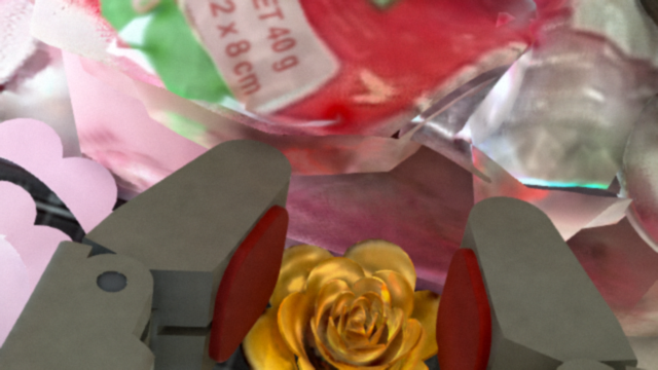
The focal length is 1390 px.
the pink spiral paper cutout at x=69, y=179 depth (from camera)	387 millimetres
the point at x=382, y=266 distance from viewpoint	326 millimetres
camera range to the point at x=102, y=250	279 millimetres
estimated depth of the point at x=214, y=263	279 millimetres
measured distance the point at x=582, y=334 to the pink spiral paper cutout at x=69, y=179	167 millimetres
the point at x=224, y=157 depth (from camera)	306 millimetres
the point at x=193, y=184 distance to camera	298 millimetres
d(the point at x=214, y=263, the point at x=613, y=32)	102 millimetres
